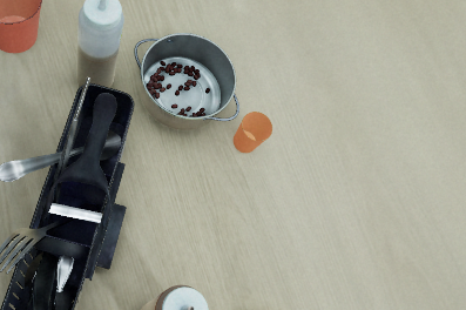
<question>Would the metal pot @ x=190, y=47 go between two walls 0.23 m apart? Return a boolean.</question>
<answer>true</answer>
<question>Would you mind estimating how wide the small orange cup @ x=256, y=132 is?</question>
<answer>0.059 m</answer>
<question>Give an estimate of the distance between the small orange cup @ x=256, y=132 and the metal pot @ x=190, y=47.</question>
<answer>0.142 m</answer>
